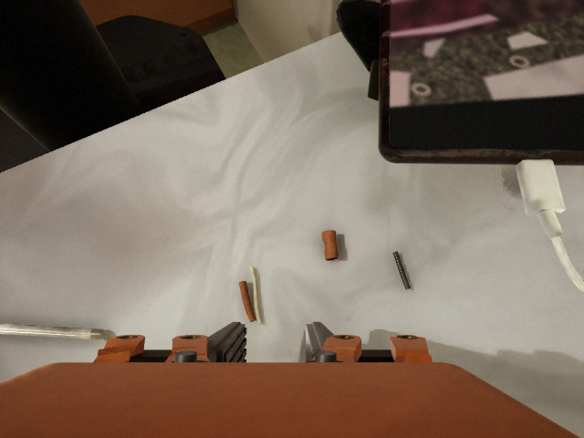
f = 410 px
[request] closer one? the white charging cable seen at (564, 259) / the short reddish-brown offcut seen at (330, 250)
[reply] The white charging cable
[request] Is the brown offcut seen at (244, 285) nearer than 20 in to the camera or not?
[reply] Yes
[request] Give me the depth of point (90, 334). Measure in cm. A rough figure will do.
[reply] About 22 cm
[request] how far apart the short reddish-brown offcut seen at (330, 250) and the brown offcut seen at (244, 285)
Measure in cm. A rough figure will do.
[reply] About 5 cm
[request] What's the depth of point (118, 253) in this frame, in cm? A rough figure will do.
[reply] About 25 cm
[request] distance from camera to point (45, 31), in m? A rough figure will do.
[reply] About 0.42 m
